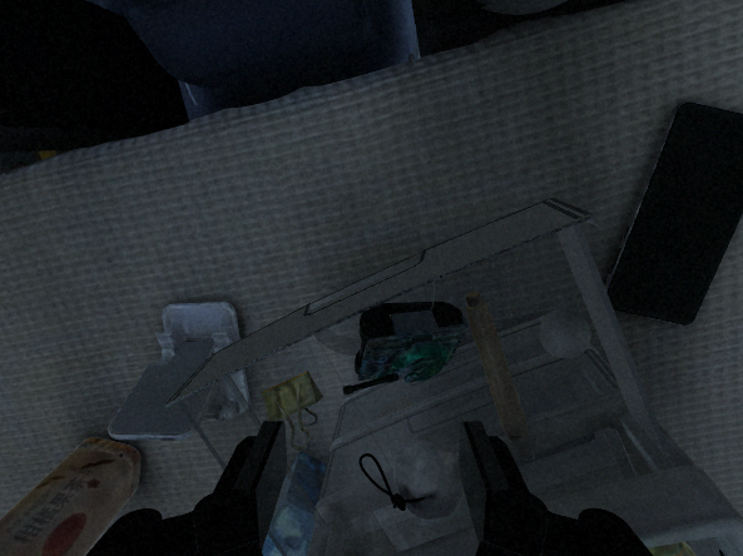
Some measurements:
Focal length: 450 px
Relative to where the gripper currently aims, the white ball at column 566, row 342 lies 9.3 centimeters right and 1.4 centimeters up.
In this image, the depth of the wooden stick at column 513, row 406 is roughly 24.0 centimeters.
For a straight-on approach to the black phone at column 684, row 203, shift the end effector 23.3 centimeters right and 7.0 centimeters up.
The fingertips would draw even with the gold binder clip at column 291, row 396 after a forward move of 9.0 centimeters.
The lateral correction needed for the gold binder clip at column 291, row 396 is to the left.
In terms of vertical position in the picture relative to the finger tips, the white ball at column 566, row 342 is further up.
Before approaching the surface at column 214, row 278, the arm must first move 14.1 centimeters left and 0.2 centimeters up.
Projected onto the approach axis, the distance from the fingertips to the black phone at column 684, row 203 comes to 19.6 centimeters.
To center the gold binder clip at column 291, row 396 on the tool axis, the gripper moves 4.8 centimeters left and 3.1 centimeters down.
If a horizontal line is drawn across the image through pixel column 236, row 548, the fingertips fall above it.
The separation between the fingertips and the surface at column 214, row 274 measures 27.4 centimeters.
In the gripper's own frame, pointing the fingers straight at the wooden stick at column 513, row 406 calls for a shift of 7.4 centimeters right and 2.8 centimeters down.
